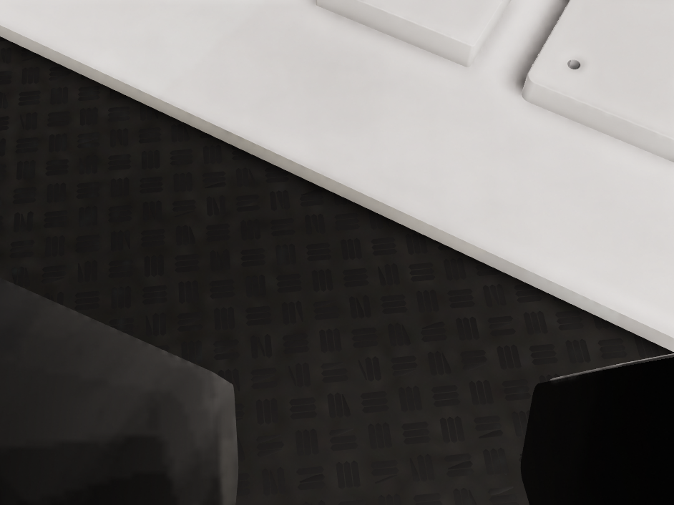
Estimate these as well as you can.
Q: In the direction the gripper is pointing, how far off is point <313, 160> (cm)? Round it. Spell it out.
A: Fourteen centimetres
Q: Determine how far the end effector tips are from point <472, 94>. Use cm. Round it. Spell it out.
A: Seventeen centimetres
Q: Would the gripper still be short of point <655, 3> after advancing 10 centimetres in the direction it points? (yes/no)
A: Yes
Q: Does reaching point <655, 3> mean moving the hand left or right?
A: Right
